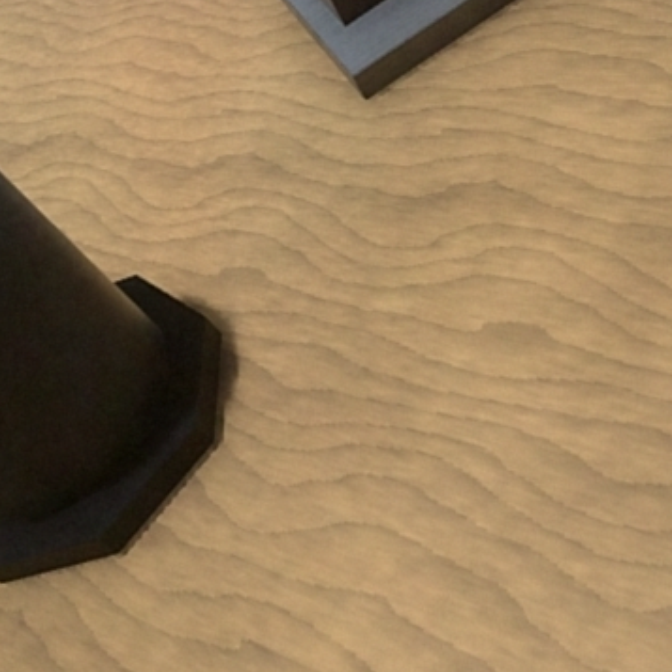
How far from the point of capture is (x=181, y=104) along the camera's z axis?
25.0 centimetres

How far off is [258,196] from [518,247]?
0.066 metres

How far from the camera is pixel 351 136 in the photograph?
214 millimetres

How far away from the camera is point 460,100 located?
205mm

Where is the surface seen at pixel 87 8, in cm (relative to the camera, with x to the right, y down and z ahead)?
(-7.3, -9.8, 30.3)

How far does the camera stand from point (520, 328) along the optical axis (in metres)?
0.164

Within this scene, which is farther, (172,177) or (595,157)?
(172,177)

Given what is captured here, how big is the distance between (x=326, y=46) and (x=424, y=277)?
71mm

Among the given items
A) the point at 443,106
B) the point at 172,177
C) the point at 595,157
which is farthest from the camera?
the point at 172,177

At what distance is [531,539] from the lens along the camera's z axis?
5.59 inches

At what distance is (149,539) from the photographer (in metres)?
0.174

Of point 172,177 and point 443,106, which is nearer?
point 443,106

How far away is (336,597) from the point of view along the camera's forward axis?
15.1cm

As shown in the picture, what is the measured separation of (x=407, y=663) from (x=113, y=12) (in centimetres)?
22.2

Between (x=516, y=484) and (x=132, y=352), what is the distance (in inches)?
2.81

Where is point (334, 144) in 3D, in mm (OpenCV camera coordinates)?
(0, -42, 215)

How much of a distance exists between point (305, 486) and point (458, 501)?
1.10 inches

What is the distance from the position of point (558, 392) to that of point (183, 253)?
95 millimetres

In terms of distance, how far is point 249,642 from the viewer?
153 mm

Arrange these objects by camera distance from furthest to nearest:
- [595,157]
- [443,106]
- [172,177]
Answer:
[172,177]
[443,106]
[595,157]

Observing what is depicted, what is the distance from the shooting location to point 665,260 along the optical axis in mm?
159

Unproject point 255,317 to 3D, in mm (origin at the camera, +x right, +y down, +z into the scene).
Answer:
(-15, -4, 195)
